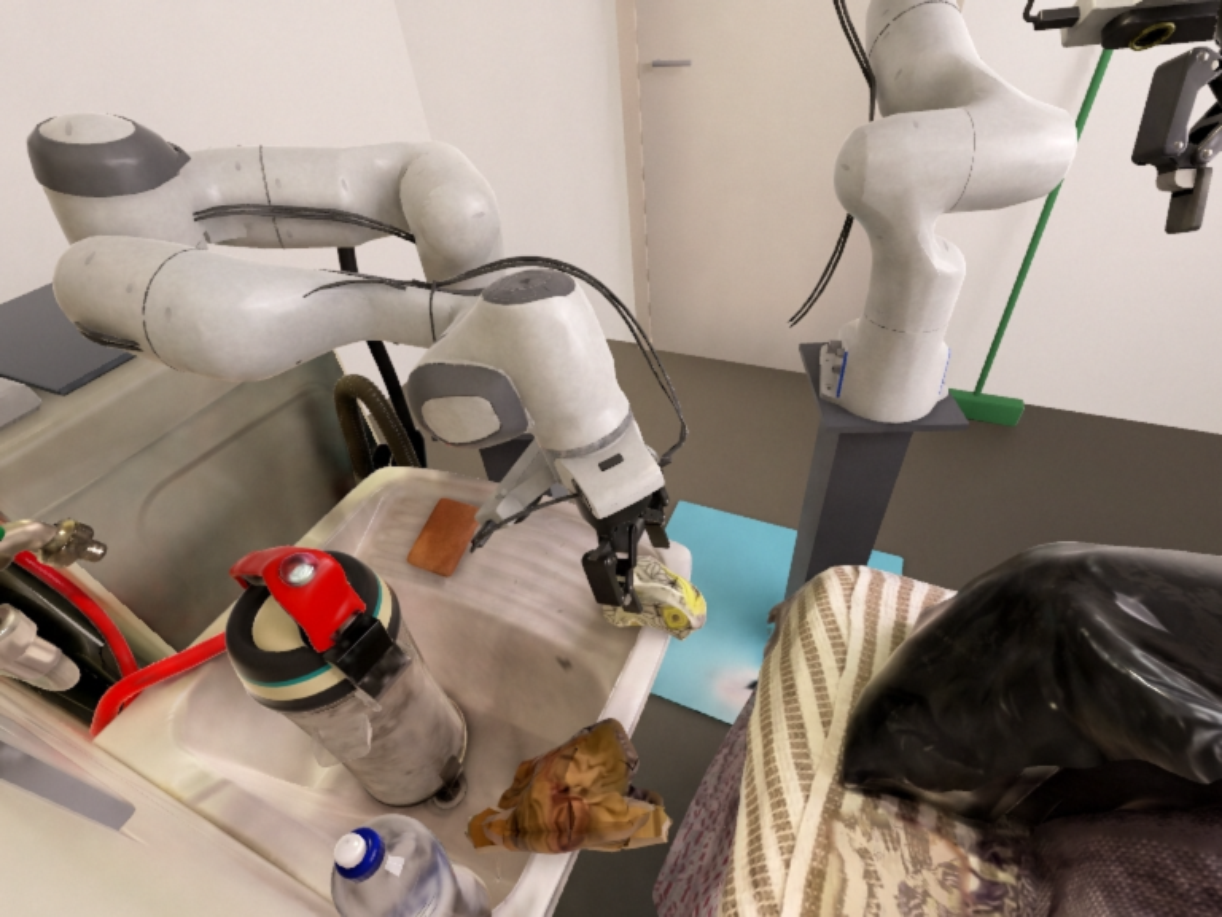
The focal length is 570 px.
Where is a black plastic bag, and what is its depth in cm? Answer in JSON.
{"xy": [1004, 694], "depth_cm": 44.8}
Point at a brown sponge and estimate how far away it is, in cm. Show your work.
Pixel: (444, 524)
Endpoints: (427, 571), (461, 503)
Size in the image = sqrt((461 - 427)^2 + (571 - 503)^2) = 76 px
Physical size ≈ 10.2 cm
Depth = focal length * physical size / size in the image = 570 * 10.2 / 76 = 76.5 cm
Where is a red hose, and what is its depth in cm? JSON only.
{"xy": [108, 702], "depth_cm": 60.4}
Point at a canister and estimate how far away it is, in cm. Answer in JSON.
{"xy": [296, 658], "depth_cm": 51.9}
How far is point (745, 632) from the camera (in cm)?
143.4
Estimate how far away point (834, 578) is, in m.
0.801
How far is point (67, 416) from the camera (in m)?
0.809
